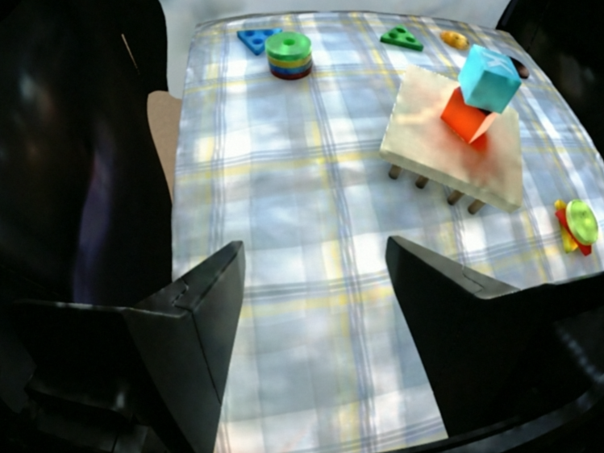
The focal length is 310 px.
Operator: Is the red block @ column 459, row 111 at a shallower depth than the multicoloured cylindrical toy @ column 277, row 62?
Robot: yes
Operator: Estimate depth: the surface at column 348, row 208. Use meters. Reply in plain English.
Robot: The camera sees the surface at column 348, row 208 at a depth of 0.228 m.
Operator: checking depth order, the cream square slab @ column 430, row 137 or the blue block @ column 492, row 73 nearer the camera? Reply in plain English.
Robot: Looking at the cream square slab @ column 430, row 137 and the blue block @ column 492, row 73, the camera sits closer to the blue block.
Operator: Find the distance between the light green disc @ column 576, row 210 and the camera. Use meters. Reply in plain English.
Robot: As far as I can tell, the light green disc @ column 576, row 210 is 0.210 m from the camera.
Operator: Is the surface at column 397, row 35 less than 0.2 m out from the lens?
Robot: no
Operator: How far into the scene is the surface at column 501, row 419, counting from the camera in meters? Reply in plain English.
Robot: Looking through the camera, the surface at column 501, row 419 is about 0.053 m away.
Operator: i need the depth for the surface at column 326, row 419
Use meters. Reply in plain English.
Robot: The estimated depth of the surface at column 326, row 419 from the camera is 0.169 m.
